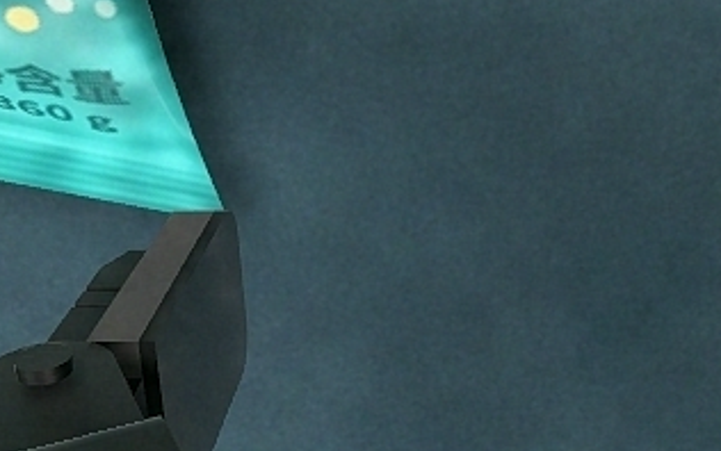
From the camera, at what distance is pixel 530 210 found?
26.3 cm

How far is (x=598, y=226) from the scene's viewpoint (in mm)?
265

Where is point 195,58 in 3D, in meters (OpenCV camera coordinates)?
(-0.033, -0.034, 0.251)

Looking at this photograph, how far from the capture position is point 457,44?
25.0 centimetres

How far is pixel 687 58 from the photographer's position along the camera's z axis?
0.824 ft

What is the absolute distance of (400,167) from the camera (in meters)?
0.260

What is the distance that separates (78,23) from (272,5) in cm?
4.4

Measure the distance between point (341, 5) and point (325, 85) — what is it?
1.7 centimetres

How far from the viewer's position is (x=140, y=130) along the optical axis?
232mm

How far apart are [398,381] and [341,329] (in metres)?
0.018

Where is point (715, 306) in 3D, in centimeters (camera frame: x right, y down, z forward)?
(8.0, 1.9, 27.2)

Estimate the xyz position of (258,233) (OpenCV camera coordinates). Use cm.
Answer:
(-2.1, 0.2, 26.5)

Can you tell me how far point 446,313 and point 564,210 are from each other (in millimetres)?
35

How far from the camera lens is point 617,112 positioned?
25.5 centimetres

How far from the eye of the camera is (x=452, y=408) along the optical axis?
0.920ft

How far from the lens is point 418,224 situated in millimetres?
264
